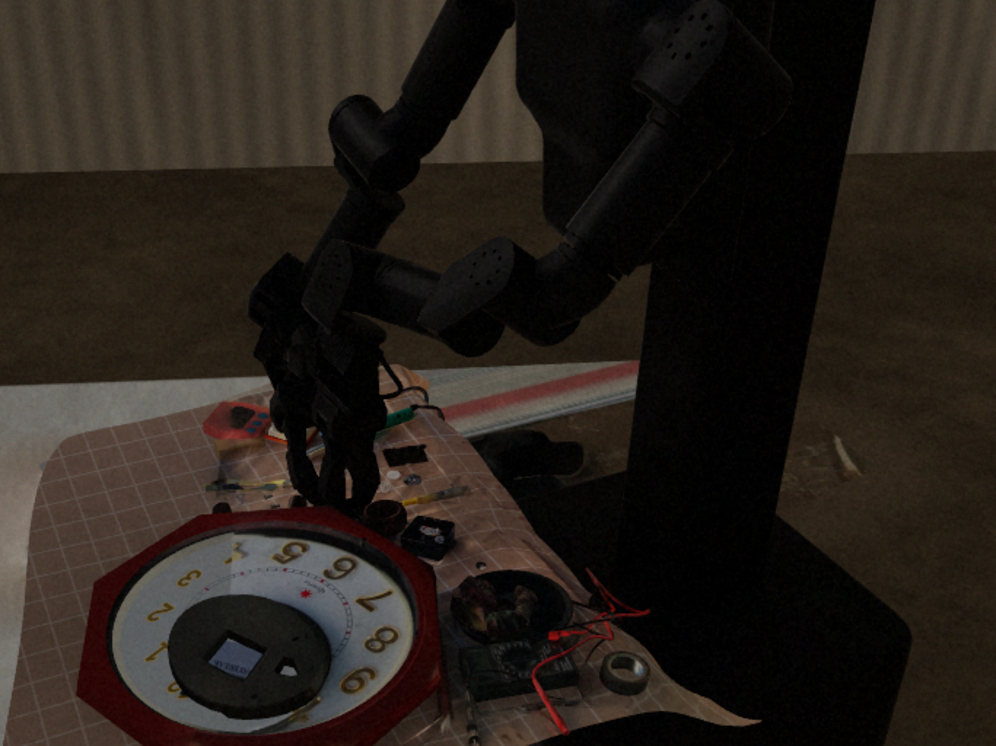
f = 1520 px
width of the dark round clock cover located at 309,647 ... 0.18 m
